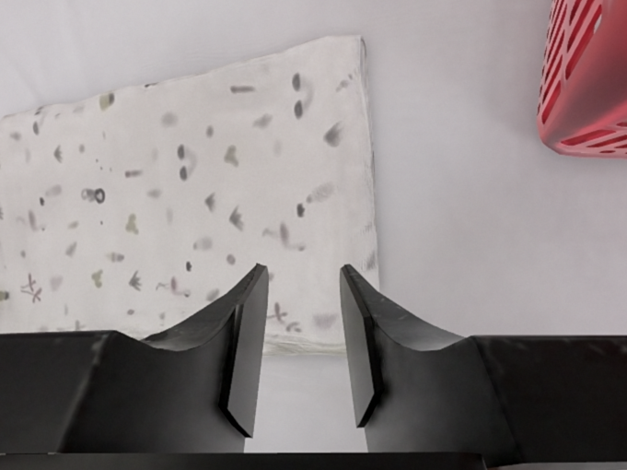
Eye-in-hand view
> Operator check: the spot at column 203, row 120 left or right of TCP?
left
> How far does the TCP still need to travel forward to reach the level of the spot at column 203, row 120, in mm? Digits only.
224
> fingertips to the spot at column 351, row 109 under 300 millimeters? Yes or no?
Yes
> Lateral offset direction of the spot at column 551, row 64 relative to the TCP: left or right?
right
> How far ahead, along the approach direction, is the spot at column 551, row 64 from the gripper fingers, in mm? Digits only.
141
